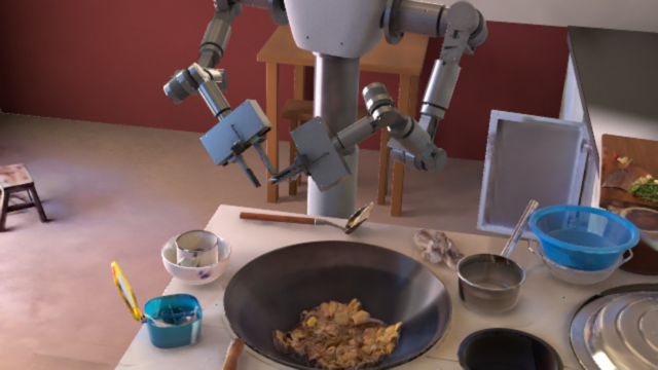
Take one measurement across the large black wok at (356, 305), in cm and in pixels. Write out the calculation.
Real size ≈ 57.4 cm
Edge pixels: (223, 305), (452, 305)
Size in the image = 452 - 223 = 229 px
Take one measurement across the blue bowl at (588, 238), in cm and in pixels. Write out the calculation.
Real size ≈ 25.6 cm
Edge pixels: (531, 230), (634, 245)
Size in the image = √((634 - 531)² + (245 - 230)²) = 104 px
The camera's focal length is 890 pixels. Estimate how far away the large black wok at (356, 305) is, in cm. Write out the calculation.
Depth = focal length · real size / size in the image = 890 · 57.4 / 229 = 223.1 cm
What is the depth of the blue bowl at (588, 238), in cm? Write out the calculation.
Depth = focal length · real size / size in the image = 890 · 25.6 / 104 = 219.1 cm
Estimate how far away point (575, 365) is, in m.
2.05
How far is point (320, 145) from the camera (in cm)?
217.0
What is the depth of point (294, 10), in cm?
260.8
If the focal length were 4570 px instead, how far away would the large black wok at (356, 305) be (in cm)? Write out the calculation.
Depth = focal length · real size / size in the image = 4570 · 57.4 / 229 = 1145.5 cm
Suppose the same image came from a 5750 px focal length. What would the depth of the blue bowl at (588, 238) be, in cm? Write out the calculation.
Depth = focal length · real size / size in the image = 5750 · 25.6 / 104 = 1415.4 cm
